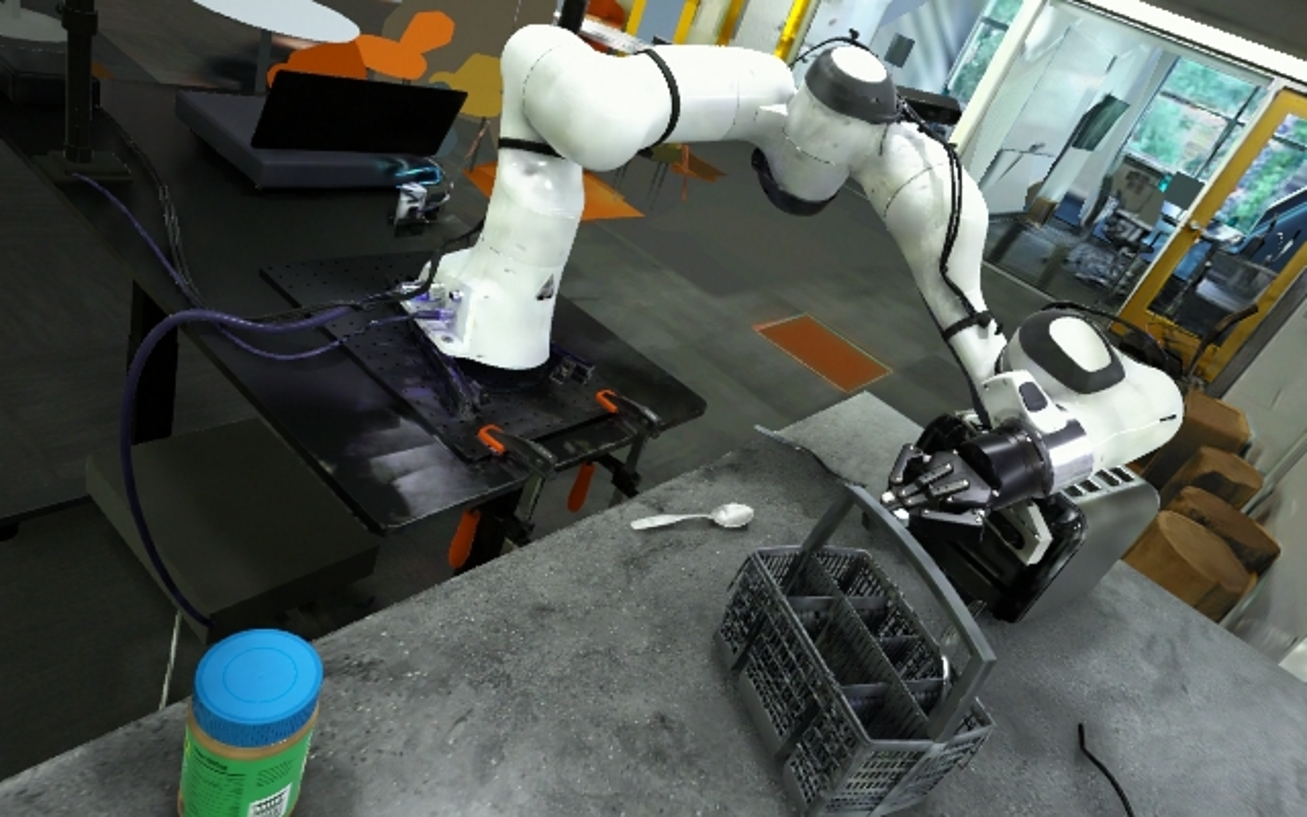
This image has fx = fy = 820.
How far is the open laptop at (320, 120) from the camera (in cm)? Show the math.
True size: about 18.9 cm
Edges: (320, 73), (320, 187)
Size in the image = 187 - 73 = 114 px
Depth = focal length * true size / size in the image = 820 * 18.9 / 114 = 135.9 cm
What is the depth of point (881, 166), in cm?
100.0
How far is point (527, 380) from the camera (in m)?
1.118
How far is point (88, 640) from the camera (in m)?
1.634
